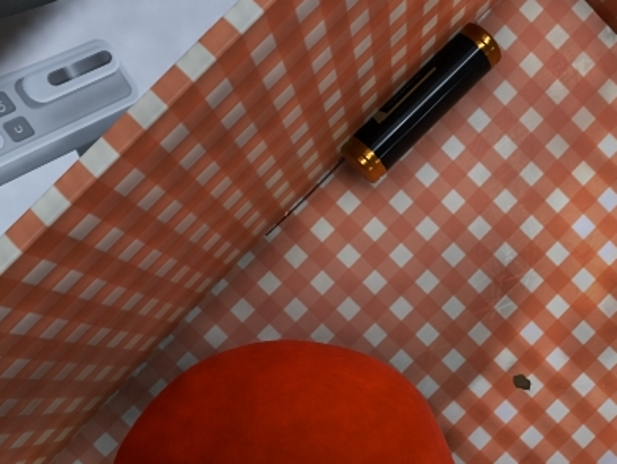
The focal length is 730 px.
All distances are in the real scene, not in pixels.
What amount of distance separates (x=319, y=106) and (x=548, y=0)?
0.09 m

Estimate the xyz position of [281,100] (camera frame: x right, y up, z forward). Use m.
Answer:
(-0.005, 0.026, 0.145)

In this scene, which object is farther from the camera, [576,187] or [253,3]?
[576,187]

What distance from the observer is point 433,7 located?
171 mm

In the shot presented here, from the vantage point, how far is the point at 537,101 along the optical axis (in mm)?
206

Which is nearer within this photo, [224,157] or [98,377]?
[224,157]

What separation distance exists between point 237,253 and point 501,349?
7.9 cm

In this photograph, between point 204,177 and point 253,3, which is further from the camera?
point 204,177

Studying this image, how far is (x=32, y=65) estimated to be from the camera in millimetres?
210

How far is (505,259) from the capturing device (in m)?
0.21

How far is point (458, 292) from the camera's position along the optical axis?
0.677ft

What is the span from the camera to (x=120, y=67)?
0.709 ft

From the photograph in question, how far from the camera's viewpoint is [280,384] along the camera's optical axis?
141mm

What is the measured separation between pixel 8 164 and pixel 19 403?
0.08 meters

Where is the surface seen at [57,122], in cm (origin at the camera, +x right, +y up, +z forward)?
(-7.3, 3.2, 21.3)

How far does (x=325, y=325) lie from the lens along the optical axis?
0.672ft

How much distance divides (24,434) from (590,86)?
0.17m
